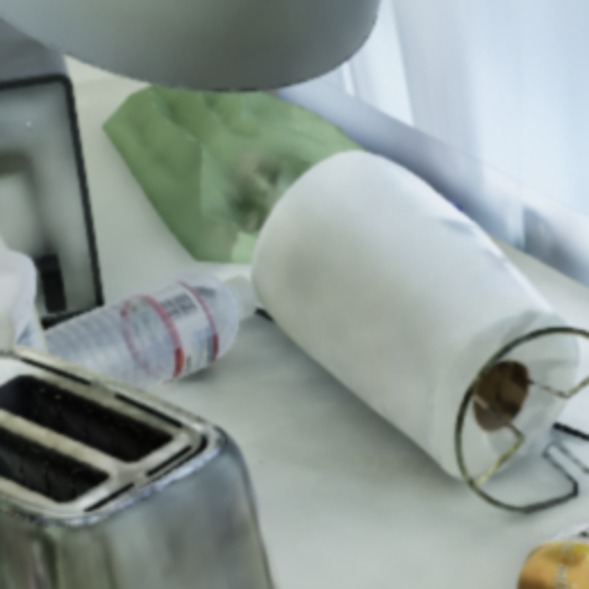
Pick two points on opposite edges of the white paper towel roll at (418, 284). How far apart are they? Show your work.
True size: about 14.0 cm
Endpoints: (338, 379), (472, 221)
Size in pixels = sqrt((472 - 338)^2 + (379 - 221)^2) = 207 px
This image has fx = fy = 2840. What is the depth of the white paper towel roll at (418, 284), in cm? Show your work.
Depth = focal length * true size / size in pixels = 2840 * 14.0 / 207 = 192.1 cm
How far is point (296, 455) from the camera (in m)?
1.894
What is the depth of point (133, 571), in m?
1.492
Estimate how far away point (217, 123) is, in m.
2.245
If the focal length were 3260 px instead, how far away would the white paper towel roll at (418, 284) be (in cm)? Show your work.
Depth = focal length * true size / size in pixels = 3260 * 14.0 / 207 = 220.5 cm
